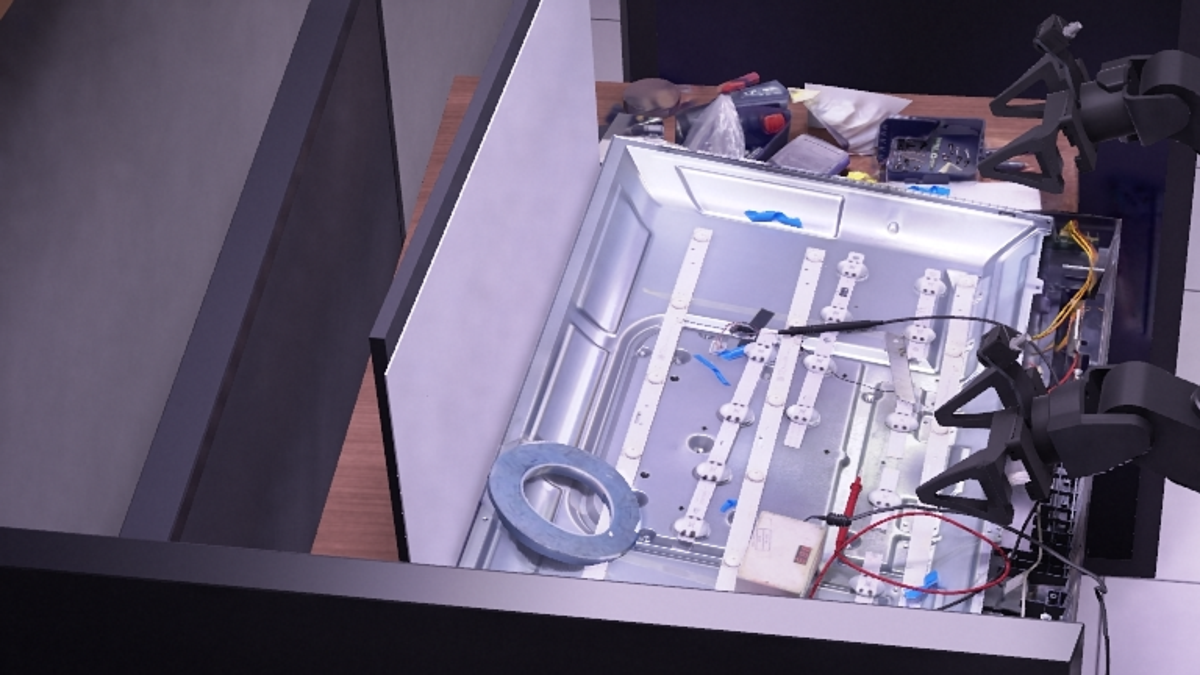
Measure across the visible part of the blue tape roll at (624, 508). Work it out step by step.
True size ≈ 13.3 cm
Edges: (492, 466), (637, 539)
Apparent size = sqrt((637 - 492)^2 + (539 - 466)^2) = 162 px
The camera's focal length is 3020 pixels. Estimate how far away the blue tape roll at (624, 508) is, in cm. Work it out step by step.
Distance from the camera = focal length * true size / apparent size = 3020 * 13.3 / 162 = 247.9 cm
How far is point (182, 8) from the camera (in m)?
3.020
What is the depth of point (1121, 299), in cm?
339.4
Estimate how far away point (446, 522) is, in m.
2.374
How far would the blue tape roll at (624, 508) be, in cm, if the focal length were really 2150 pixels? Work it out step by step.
Distance from the camera = focal length * true size / apparent size = 2150 * 13.3 / 162 = 176.5 cm
